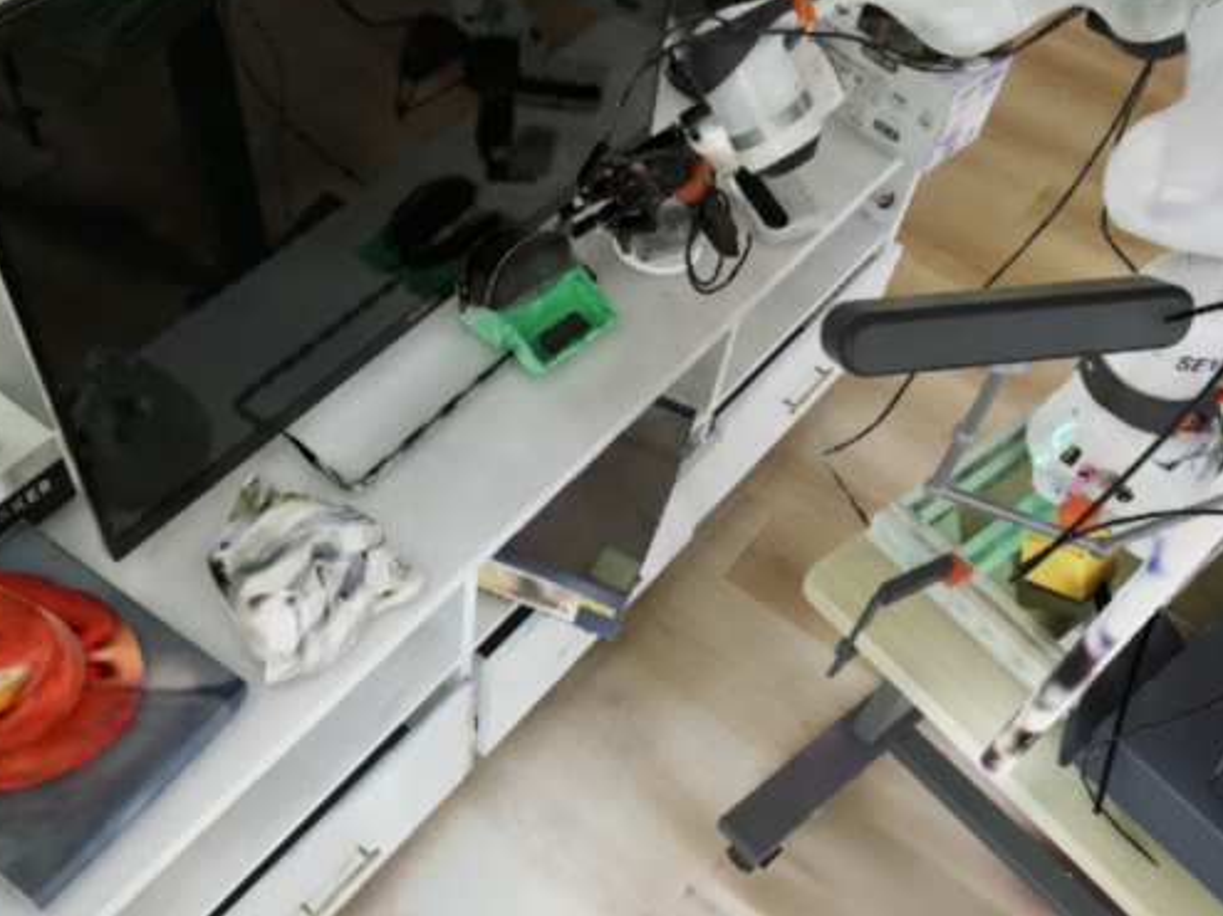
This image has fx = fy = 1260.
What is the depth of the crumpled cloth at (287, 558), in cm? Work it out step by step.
Physical size ≈ 18.9 cm
Edges: (237, 496), (355, 641)
Size in the image = √((355 − 237)² + (641 − 496)²) = 187 px
Depth = focal length × physical size ÷ size in the image = 1260 × 18.9 ÷ 187 = 127.3 cm
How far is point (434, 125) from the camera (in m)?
1.324
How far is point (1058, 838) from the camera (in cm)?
115.5
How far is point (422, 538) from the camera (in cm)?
139.5
